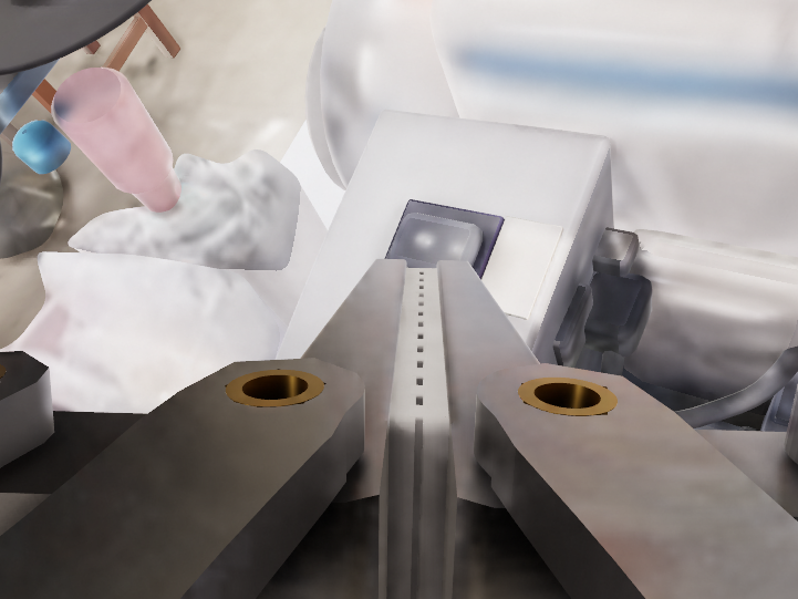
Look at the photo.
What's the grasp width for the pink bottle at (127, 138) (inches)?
About 1.3 in
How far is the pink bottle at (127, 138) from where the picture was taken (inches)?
About 11.9 in
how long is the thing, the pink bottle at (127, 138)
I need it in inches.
About 3.0 in
